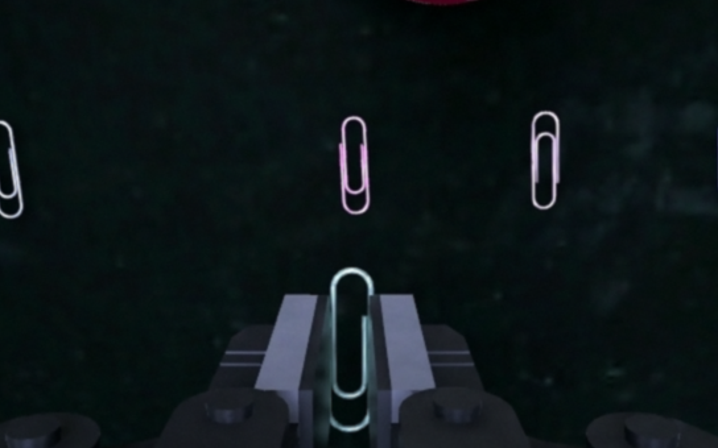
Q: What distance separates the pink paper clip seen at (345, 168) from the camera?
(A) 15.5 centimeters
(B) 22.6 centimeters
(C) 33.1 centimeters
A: B
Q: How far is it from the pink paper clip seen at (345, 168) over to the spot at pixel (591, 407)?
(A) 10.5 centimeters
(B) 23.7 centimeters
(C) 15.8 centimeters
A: A
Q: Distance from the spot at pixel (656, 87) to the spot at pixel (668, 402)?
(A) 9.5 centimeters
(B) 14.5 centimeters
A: A
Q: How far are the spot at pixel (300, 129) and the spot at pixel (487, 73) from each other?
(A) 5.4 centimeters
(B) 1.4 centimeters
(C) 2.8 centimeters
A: A
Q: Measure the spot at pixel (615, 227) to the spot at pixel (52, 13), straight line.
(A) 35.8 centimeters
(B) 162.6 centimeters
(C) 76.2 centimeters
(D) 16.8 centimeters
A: D
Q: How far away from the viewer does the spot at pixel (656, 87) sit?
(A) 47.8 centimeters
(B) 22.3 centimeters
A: B
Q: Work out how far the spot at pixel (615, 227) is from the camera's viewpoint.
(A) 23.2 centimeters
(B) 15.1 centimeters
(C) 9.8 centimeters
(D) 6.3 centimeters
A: A
